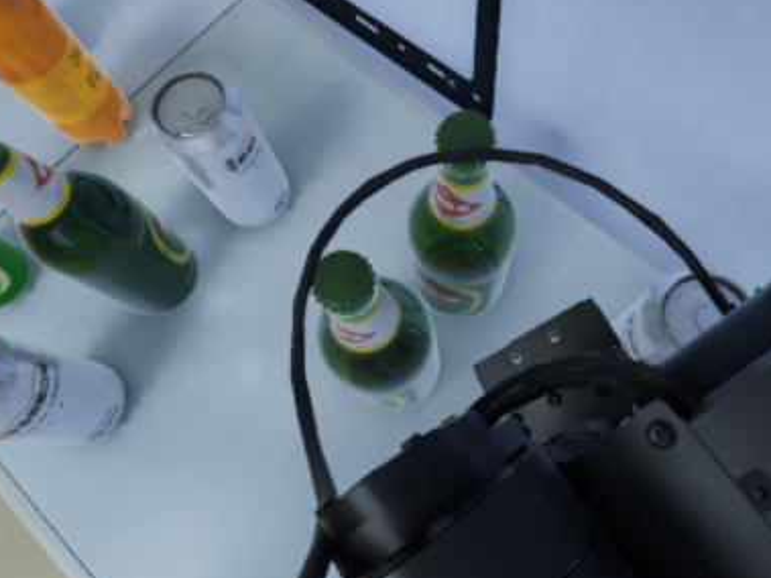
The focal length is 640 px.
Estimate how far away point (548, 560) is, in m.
0.099
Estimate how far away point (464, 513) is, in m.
0.100
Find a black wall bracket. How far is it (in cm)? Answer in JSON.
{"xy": [413, 60], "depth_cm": 63.0}
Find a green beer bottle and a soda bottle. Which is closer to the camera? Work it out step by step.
Green beer bottle: at (108, 239), depth ~ 43.2 cm
Soda bottle: at (72, 88), depth ~ 53.4 cm
Depths: 43.2 < 53.4
Answer: green beer bottle
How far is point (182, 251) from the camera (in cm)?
53.4
